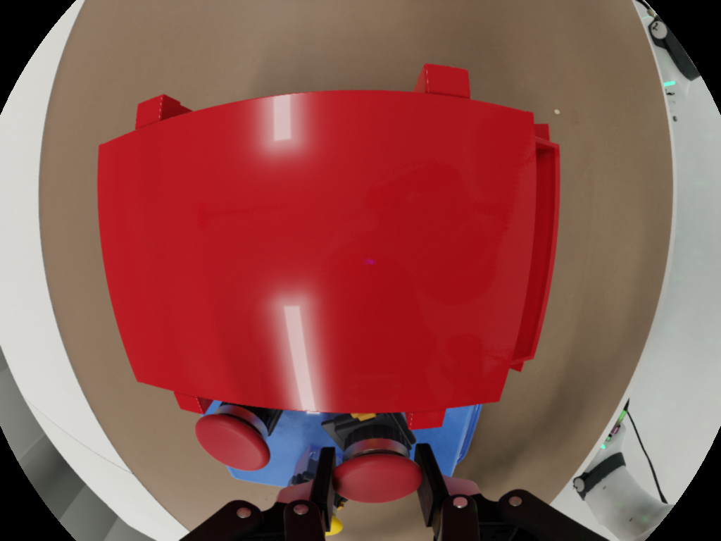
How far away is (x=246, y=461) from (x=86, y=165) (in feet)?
0.986

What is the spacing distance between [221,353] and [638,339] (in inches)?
16.35

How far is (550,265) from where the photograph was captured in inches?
3.57

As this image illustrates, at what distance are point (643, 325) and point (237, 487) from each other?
0.559 meters

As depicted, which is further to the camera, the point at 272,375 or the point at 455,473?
the point at 455,473

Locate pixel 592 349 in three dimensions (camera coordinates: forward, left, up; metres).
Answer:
(0.202, -0.244, -0.083)

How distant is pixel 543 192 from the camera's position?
0.088 m

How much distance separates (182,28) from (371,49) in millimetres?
173

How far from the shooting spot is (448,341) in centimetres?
7.2

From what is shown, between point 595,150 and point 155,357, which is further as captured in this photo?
point 595,150

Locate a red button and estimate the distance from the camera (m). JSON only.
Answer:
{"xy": [228, 432], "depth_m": 0.094}

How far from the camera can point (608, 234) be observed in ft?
0.571

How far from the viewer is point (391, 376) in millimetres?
75

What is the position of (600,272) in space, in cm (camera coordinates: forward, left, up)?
(18.3, -22.5, -0.2)

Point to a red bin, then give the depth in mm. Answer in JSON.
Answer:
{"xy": [253, 285], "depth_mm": 68}

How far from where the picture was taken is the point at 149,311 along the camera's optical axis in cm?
7.0

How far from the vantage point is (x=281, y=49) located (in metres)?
0.143

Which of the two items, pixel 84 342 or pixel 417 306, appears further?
pixel 84 342

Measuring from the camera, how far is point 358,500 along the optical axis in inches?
3.59
